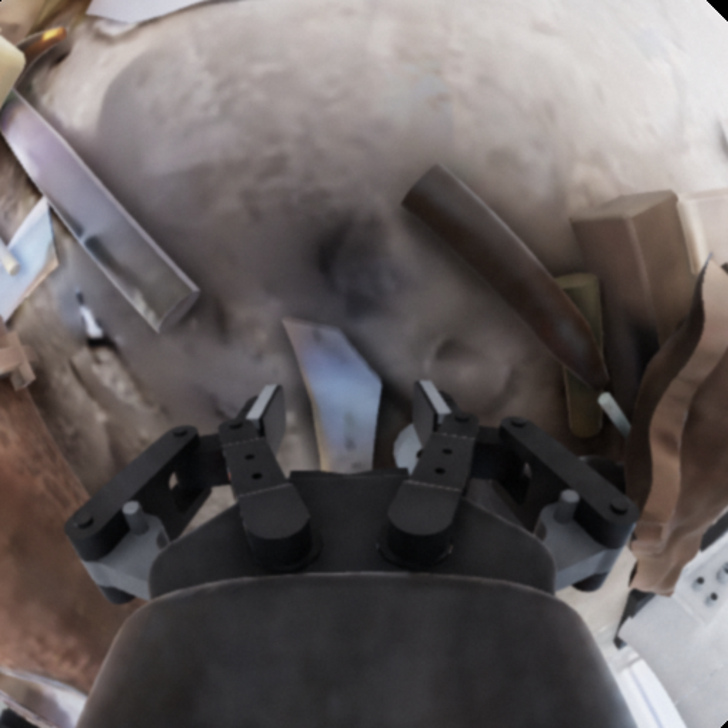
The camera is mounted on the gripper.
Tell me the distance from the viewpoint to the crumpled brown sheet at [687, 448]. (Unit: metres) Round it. The depth is 0.11 metres.
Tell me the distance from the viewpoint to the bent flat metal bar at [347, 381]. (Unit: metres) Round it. The depth is 0.16 metres.
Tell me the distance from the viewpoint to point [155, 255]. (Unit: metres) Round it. The depth is 0.12 metres.
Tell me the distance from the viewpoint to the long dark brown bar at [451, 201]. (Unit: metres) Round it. The depth is 0.12 metres.
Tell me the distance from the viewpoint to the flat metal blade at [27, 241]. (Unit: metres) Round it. The depth is 0.13 metres.
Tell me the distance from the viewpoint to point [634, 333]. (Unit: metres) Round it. The depth is 0.14 metres.
